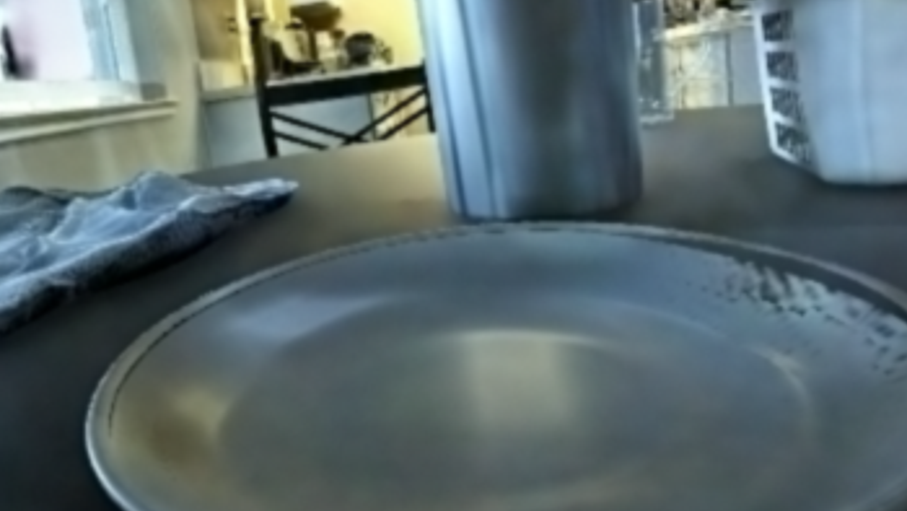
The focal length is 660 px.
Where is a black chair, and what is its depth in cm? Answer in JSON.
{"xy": [278, 97], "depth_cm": 148.2}
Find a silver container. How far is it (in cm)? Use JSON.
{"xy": [522, 84], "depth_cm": 37.9}
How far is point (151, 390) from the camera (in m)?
0.177
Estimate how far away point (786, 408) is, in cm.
15.1
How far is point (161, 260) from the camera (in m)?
0.394
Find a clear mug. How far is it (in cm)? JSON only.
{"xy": [651, 99], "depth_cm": 78.4}
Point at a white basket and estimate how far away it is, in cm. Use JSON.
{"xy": [869, 81], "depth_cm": 34.8}
